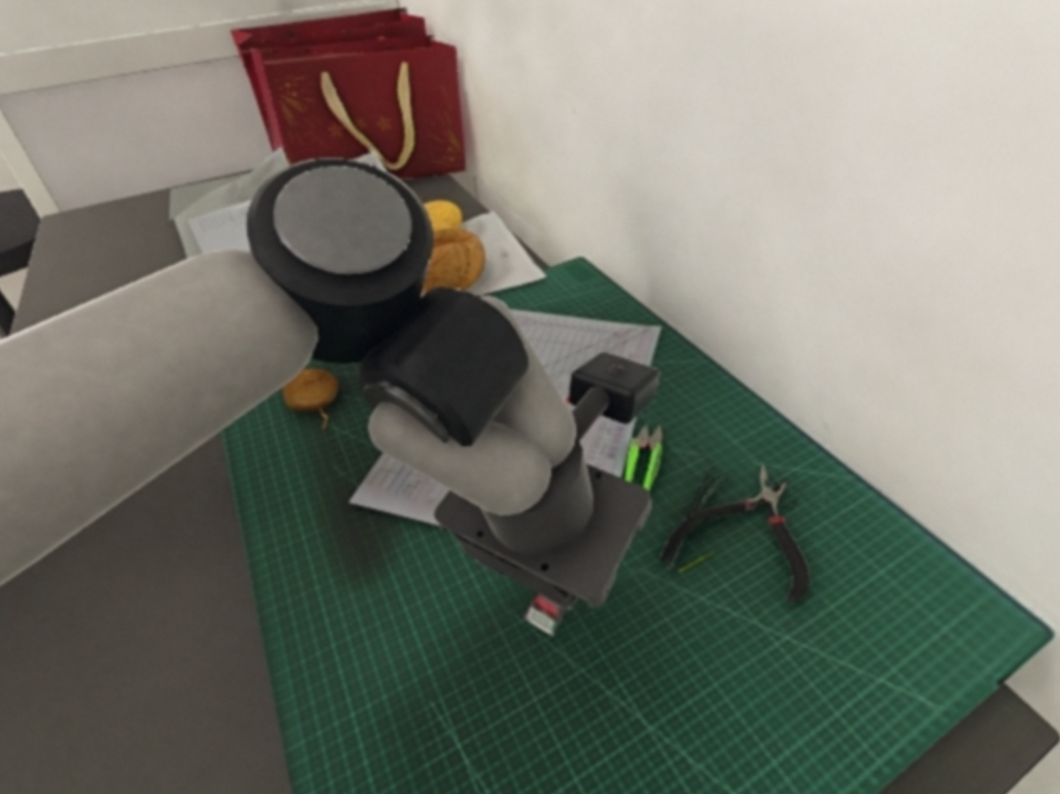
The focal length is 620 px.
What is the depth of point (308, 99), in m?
0.917
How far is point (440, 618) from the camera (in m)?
0.431
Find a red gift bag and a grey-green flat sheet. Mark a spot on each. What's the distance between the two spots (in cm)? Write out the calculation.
Red gift bag: at (330, 114), depth ≈ 93.9 cm
Grey-green flat sheet: at (249, 187), depth ≈ 95.2 cm
Difference in the image plane ≈ 16.6 cm
Depth difference = 95.2 − 93.9 = 1.3 cm
Distance = √(difference in the image plane² + depth difference²) = √(16.6² + 1.3²) = 16.7 cm
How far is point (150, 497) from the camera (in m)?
0.534
